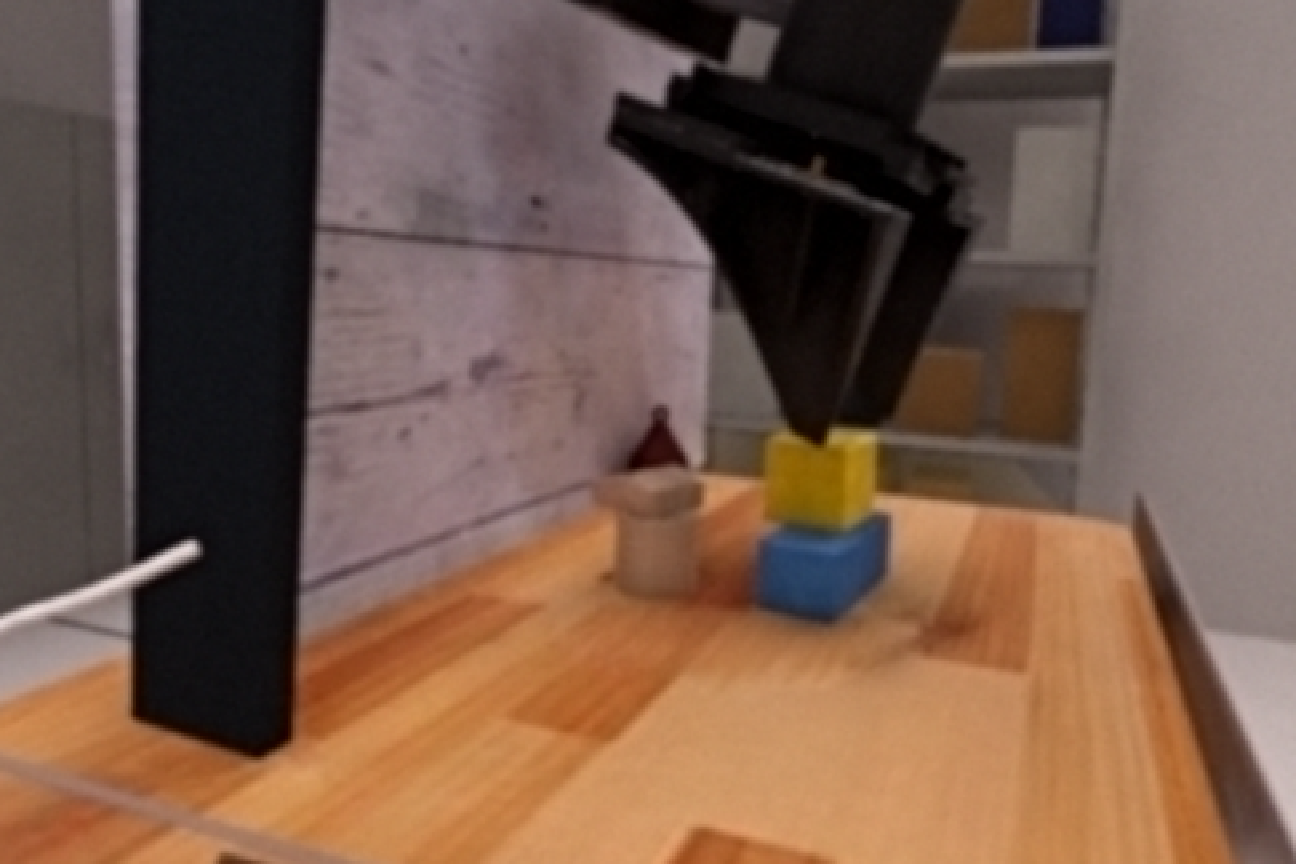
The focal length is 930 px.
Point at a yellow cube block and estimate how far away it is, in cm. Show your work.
Location: (798, 476)
Opposite edges: (765, 479), (874, 483)
Apparent size = sqrt((874 - 765)**2 + (483 - 479)**2) = 109 px
Real size ~ 4.2 cm
Distance = focal length * real size / apparent size = 930 * 4.2 / 109 = 35.8 cm
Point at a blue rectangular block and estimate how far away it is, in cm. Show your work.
Location: (852, 564)
Opposite edges: (822, 530), (822, 624)
Apparent size = 624 - 530 = 94 px
Real size ~ 3.2 cm
Distance = focal length * real size / apparent size = 930 * 3.2 / 94 = 31.7 cm
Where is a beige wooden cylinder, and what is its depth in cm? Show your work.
Location: (644, 569)
Opposite edges: (614, 554), (698, 554)
Apparent size = 698 - 614 = 84 px
Real size ~ 3.1 cm
Distance = focal length * real size / apparent size = 930 * 3.1 / 84 = 34.3 cm
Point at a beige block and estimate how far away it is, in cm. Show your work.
Location: (662, 486)
Opposite edges: (596, 503), (703, 484)
Apparent size = sqrt((703 - 596)**2 + (503 - 484)**2) = 109 px
Real size ~ 4.0 cm
Distance = focal length * real size / apparent size = 930 * 4.0 / 109 = 34.1 cm
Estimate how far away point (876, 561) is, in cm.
34.8
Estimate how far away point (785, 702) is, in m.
0.255
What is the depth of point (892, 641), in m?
0.302
